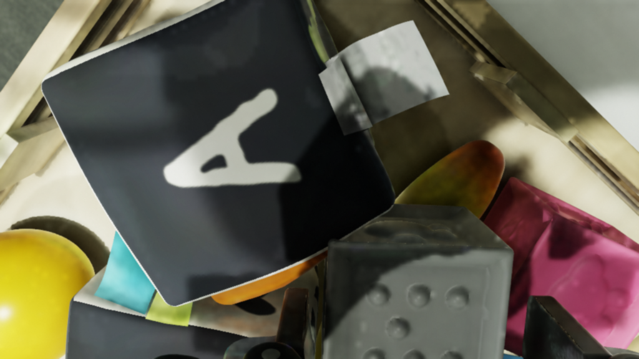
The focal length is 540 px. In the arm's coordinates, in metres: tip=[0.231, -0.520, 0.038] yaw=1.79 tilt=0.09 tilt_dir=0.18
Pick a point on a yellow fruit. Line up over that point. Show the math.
Yellow fruit: pixel (474, 191)
Where the gripper would land: (395, 254)
Offset right in the picture: about 0.029 m
Offset up in the picture: about 0.025 m
Picture right, in the arm's axes = (cos(yaw), sin(yaw)) = (cos(1.79), sin(1.79)) = (-0.217, 0.976)
Picture up, in the arm's axes = (-sin(yaw), cos(yaw)) = (-0.976, -0.217)
Move = offset right * picture right + offset up * picture up = 0.029 * (-0.217, 0.976) + 0.025 * (-0.976, -0.217) = (-0.031, 0.023) m
Target = tip + move = (0.231, -0.520) + (-0.031, 0.023) = (0.200, -0.497) m
Distance to move = sqrt((-0.031)^2 + 0.023^2) = 0.039 m
Lined up already (within 0.02 m)? 0.039 >= 0.02, so no
